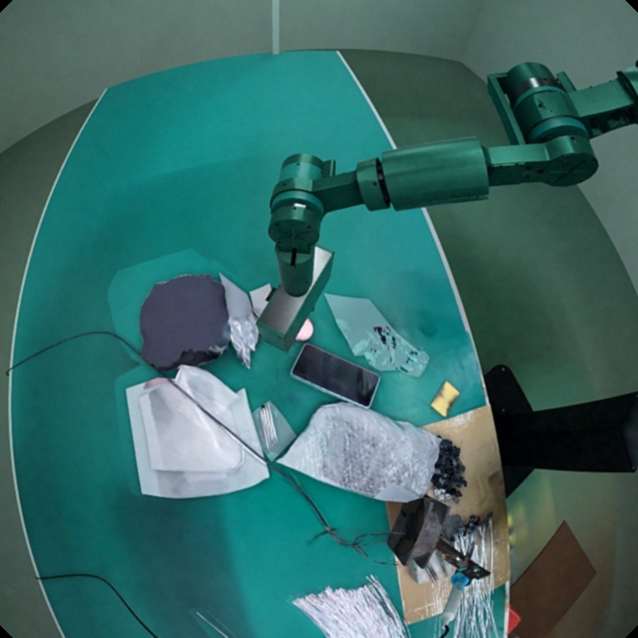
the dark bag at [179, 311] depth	55.8cm.
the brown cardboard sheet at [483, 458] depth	54.0cm.
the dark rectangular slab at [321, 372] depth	56.8cm.
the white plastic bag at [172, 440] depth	49.6cm.
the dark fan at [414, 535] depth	41.3cm.
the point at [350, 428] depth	52.3cm.
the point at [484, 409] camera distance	57.7cm.
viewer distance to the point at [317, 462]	50.6cm.
